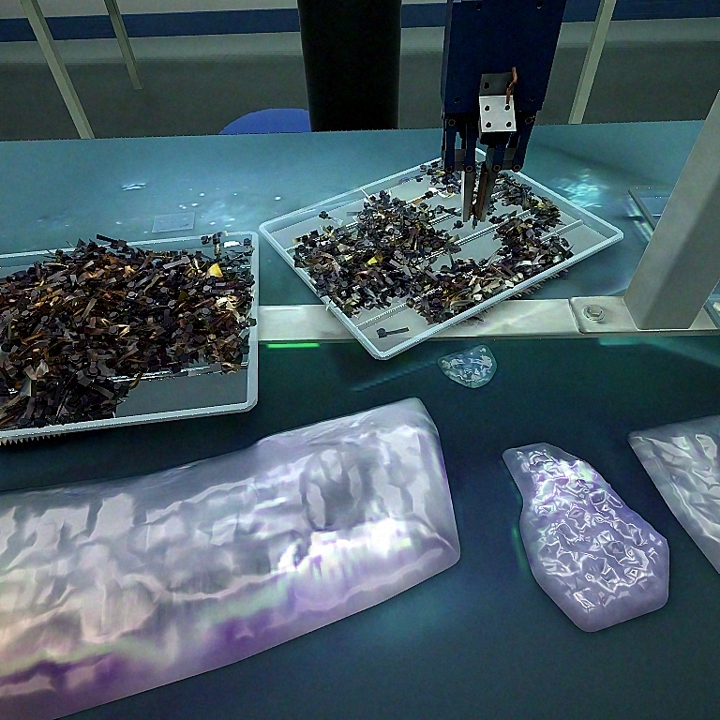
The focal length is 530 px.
Is the camera closer to the white-rimmed tray seen at 168,401 than to the clear plastic bag seen at 312,529?
no
At what distance from the camera does the crumpled bag seen at 584,564 appear?
roughly 32.4 centimeters
In this picture, how far from the camera is the surface at 71,372?
roughly 42.7 centimeters
Tell me the distance from the viewpoint to the surface at 281,124.
roughly 136.7 centimeters
Who is nearer to the camera, the surface at 35,638 or the surface at 530,81?
the surface at 35,638
Is the surface at 124,318 farther from the camera than the surface at 458,22, or is it the other way around?
the surface at 124,318
Tell me the distance from the viewpoint to the surface at 297,496.
roughly 35.8 centimeters
Estimate the distance that separates the crumpled bag seen at 584,564 and the surface at 458,22.
roughly 38.6 centimeters
